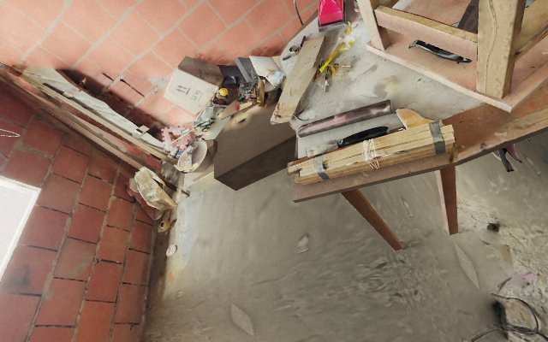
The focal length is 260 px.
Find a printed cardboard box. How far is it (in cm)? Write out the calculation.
Location: (193, 85)
Edge pixels: (181, 107), (206, 62)
Size in pixels = √((206 - 181)² + (107 - 62)²) = 51 px
Actual size ≈ 37.0 cm
Distance from the camera = focal length × actual size / size in pixels = 260 × 37.0 / 51 = 188.6 cm
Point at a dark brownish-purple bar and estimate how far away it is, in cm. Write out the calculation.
Location: (337, 120)
Edge pixels: (297, 132), (392, 106)
Size in pixels = √((392 - 297)² + (132 - 106)²) = 98 px
Actual size ≈ 23.6 cm
Distance from the camera = focal length × actual size / size in pixels = 260 × 23.6 / 98 = 62.6 cm
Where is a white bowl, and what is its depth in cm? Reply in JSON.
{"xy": [193, 156], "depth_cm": 210.7}
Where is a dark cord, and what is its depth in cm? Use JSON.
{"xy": [532, 331], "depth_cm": 90.4}
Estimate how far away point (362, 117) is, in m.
0.61
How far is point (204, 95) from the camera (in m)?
1.80
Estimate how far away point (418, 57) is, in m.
0.60
